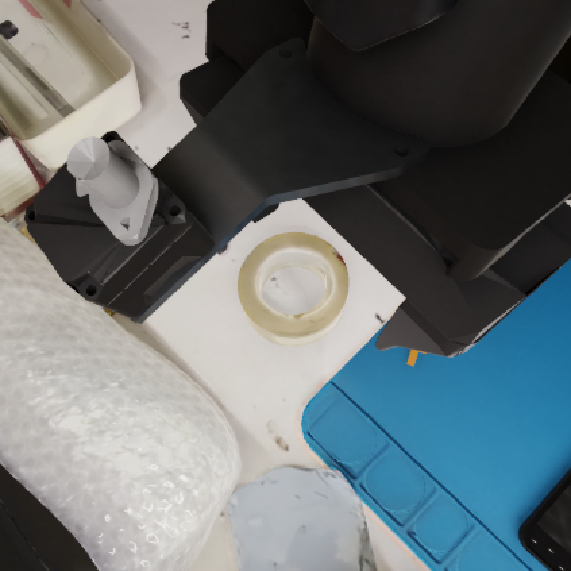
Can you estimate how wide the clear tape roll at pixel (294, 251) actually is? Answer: 6.2 centimetres
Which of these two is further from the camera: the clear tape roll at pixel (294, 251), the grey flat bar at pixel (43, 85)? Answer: the grey flat bar
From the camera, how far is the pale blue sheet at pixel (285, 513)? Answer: 27.0 centimetres
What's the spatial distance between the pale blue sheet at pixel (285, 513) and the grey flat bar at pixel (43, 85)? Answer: 33.2 centimetres
